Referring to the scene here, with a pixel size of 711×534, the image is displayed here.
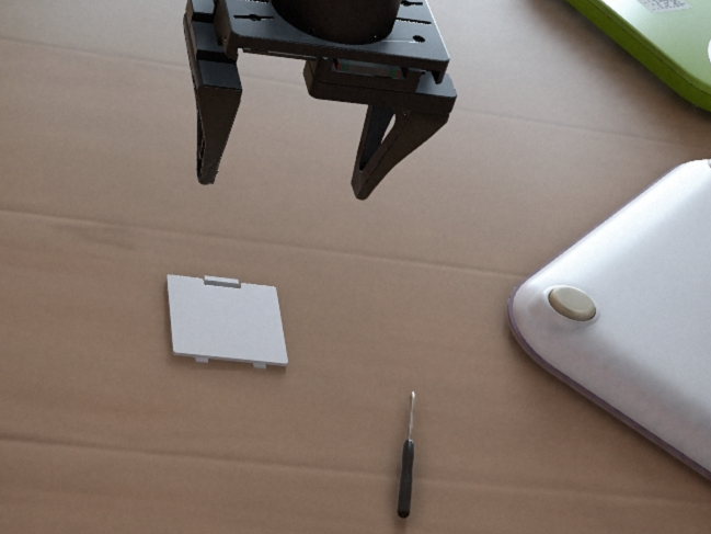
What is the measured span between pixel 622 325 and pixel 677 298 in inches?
2.04

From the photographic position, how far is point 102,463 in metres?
0.74

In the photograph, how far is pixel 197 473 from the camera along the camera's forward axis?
75.2 centimetres

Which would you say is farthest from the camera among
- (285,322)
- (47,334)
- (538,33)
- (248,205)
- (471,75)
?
(538,33)

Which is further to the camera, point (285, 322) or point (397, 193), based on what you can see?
point (397, 193)

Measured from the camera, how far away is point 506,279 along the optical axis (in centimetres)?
93.6

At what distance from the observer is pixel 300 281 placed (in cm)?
88.3

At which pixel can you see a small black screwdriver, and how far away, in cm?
(404, 502), 76.3 cm

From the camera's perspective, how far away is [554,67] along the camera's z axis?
1.15m

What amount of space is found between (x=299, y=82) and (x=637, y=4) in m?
0.30

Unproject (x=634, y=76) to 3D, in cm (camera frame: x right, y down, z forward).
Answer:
(20.0, -13.7, 117.3)

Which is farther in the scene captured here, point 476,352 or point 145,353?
point 476,352

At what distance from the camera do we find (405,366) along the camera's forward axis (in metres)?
0.85

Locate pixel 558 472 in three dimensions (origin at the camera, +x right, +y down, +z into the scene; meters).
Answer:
(0.101, 0.102, 0.818)

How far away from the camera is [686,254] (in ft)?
3.17

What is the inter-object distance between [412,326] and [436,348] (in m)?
0.02

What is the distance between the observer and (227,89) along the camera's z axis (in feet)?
2.34

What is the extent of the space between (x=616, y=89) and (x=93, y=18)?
0.37 metres

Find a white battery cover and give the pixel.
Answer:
[250, 338]
